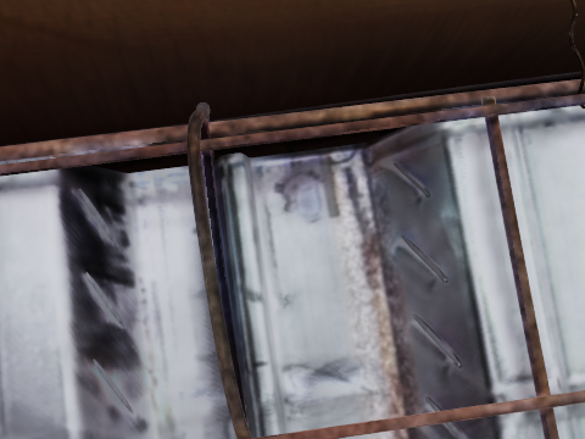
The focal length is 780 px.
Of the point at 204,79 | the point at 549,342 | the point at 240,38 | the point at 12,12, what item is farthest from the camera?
the point at 204,79

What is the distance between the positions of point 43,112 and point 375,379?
0.28m

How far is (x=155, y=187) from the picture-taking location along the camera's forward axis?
0.46m

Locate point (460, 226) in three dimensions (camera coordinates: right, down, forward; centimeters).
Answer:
(9.1, 0.4, 42.9)

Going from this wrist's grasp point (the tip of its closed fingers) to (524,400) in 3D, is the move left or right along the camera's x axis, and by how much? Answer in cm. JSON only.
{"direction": "right", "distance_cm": 11.3}

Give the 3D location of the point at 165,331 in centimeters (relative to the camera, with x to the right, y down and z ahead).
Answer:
(-7.3, 6.4, 44.9)

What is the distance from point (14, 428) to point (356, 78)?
31.7 centimetres

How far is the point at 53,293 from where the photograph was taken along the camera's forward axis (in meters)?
0.40

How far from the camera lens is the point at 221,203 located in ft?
1.51

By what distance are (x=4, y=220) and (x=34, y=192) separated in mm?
21

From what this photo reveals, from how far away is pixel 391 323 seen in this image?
0.46 m

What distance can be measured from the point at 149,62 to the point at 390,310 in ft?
0.67

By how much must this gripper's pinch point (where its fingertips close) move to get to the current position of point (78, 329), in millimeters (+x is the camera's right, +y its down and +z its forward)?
(-111, 53, 306)

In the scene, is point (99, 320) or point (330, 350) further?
point (330, 350)

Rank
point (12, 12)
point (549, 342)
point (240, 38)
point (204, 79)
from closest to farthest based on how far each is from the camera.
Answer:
1. point (12, 12)
2. point (549, 342)
3. point (240, 38)
4. point (204, 79)

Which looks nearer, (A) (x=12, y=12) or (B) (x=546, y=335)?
(A) (x=12, y=12)

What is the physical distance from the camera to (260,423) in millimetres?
430

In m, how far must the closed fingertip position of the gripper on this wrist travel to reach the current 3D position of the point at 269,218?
0.37

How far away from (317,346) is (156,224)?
0.12m

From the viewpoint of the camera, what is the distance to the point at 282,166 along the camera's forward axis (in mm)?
471

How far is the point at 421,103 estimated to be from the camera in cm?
43.3

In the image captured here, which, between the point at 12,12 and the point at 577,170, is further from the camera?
the point at 577,170

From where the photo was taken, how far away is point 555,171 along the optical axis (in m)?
0.43

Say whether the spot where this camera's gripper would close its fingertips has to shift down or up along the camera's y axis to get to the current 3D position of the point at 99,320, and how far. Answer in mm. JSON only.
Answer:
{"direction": "down", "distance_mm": 50}

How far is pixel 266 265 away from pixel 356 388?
87 millimetres

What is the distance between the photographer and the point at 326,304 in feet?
1.50

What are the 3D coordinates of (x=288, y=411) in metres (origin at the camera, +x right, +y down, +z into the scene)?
(-0.002, 0.109, 0.446)
